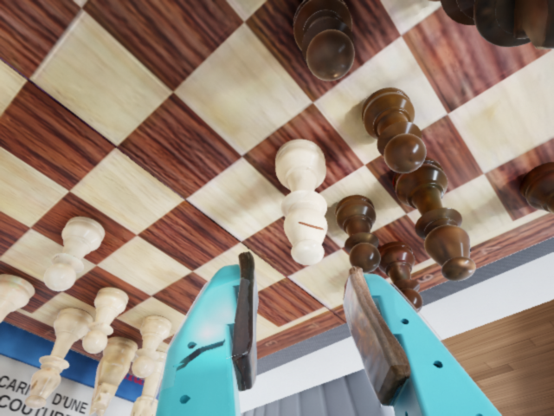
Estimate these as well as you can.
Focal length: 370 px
If you stretched a string from the dark brown pawn at (400, 142) straight to the point at (144, 73), how long would it be? Tell me briefly. They're about 7.5 cm apart.
How far from the camera would you say the white pawn at (114, 302) is? Tell me briefly. Roughly 17.4 cm.
Which of the dark brown pawn at (400, 142) and the white bishop at (305, 166) is the camera farther from? Tell me briefly. That would be the white bishop.
Please tell me the depth of the point at (383, 50) as seen from the camera. Tell me briefly. Around 10.5 cm.
Please report the distance between the lens and the dark brown bishop at (448, 244). Tell me briefly. Maybe 10.2 cm.
Where along the depth axis is the point at (471, 20), counting from the camera? Tell me briefly. That's 7.2 cm.
How far away from the viewer does the point at (243, 22) sit? Tell me briefly. It's about 10.0 cm away.
which one is more distant the point at (389, 369) or the point at (462, 159)
Tell me briefly. The farther one is the point at (462, 159).
